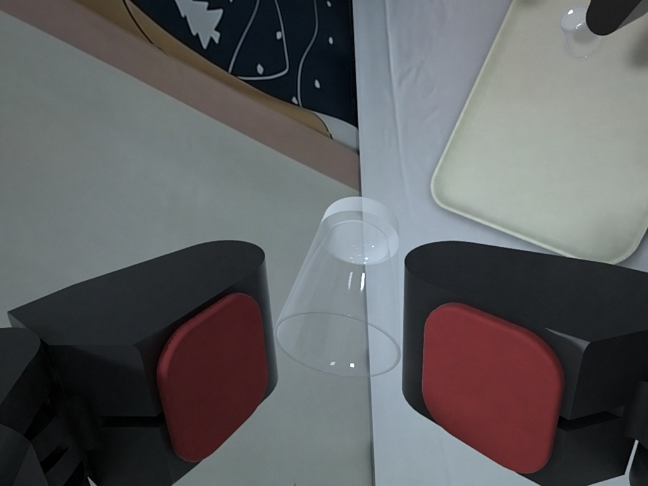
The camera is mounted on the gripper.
Depth to the surface at (492, 354), please. Measure in inches.
Roughly 3.8 inches from the viewpoint.
Camera distance of the clear shot glass at (328, 309)? Measure in inches.
Roughly 4.4 inches from the viewpoint.
Is the surface at (336, 142) in front of the surface at (538, 83), as seen from the camera? (yes/no)
no
Which is at less depth: the surface at (546, 47) or the surface at (171, 135)?
The closer one is the surface at (171, 135).
What is the distance between the camera and the surface at (21, 478)? Measure in inches.
2.6 inches, roughly.
